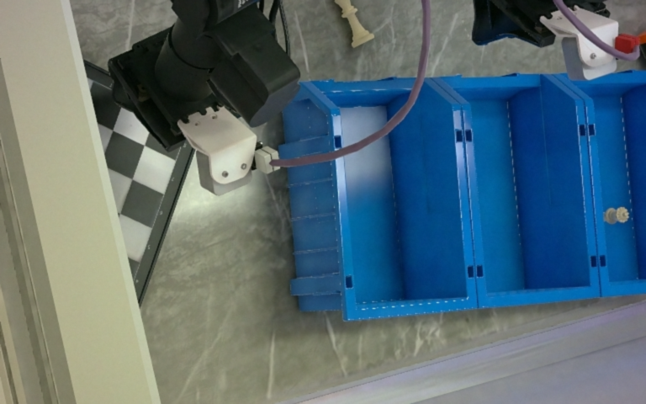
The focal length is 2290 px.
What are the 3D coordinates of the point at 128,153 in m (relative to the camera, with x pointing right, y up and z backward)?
(-0.186, 0.046, -2.179)

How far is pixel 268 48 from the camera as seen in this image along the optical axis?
194.2 centimetres

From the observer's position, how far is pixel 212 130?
2.028 m

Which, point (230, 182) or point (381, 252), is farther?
point (381, 252)

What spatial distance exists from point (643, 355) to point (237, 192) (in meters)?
0.429

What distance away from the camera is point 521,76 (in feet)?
7.792

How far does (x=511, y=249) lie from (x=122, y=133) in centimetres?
47.4

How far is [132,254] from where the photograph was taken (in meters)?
2.173

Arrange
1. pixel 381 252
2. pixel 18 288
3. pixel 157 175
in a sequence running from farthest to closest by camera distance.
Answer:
pixel 381 252
pixel 157 175
pixel 18 288

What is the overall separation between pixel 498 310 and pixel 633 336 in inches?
7.54

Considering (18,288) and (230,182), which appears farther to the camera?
(230,182)

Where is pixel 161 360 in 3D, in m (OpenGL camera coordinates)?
(-0.155, -0.153, -2.205)

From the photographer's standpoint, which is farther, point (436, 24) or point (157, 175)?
point (436, 24)

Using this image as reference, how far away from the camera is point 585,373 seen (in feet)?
7.156

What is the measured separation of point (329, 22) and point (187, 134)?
353 millimetres

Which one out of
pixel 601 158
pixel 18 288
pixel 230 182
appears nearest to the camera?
pixel 18 288

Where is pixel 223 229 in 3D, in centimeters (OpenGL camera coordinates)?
(-9.8, -2.7, -224.9)

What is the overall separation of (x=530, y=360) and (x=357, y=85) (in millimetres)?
381

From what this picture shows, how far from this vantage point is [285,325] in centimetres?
227.7

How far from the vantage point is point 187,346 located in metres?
2.220

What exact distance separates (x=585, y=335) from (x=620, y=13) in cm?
35.8

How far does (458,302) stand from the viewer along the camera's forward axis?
88.48 inches

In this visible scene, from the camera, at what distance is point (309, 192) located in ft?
7.391
